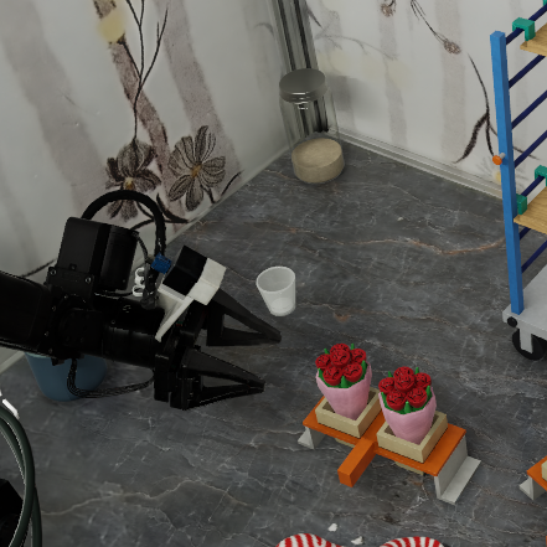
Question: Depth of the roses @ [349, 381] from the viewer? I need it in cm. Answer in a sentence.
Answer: The distance between the camera and the roses @ [349, 381] comes out to 111 cm.

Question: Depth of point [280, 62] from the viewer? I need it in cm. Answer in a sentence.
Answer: The distance between the camera and point [280, 62] comes out to 159 cm.

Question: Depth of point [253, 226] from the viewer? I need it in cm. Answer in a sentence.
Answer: The distance between the camera and point [253, 226] comes out to 149 cm.

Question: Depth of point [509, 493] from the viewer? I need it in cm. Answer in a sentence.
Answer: The distance between the camera and point [509, 493] comes out to 110 cm.

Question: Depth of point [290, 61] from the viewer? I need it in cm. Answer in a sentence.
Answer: The distance between the camera and point [290, 61] comes out to 159 cm.

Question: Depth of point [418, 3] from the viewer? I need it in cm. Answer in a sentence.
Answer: The distance between the camera and point [418, 3] comes out to 141 cm.

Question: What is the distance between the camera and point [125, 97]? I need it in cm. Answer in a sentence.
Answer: Along the camera's viewing axis, point [125, 97] is 143 cm out.

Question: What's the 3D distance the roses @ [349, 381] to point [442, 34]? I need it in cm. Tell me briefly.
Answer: Straight-line distance, the roses @ [349, 381] to point [442, 34]: 52 cm.

